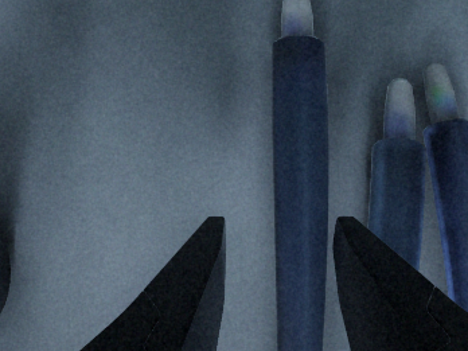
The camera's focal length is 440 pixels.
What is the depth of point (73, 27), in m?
0.135
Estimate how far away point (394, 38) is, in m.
0.144
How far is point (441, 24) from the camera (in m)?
0.147
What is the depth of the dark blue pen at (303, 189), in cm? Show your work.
Actual size ≈ 1.5 cm
Edge pixels: (273, 189), (327, 189)
Size in pixels = 327 - 273 = 54 px
Distance from the camera = focal length · actual size / size in pixels = 440 · 1.5 / 54 = 12.2 cm
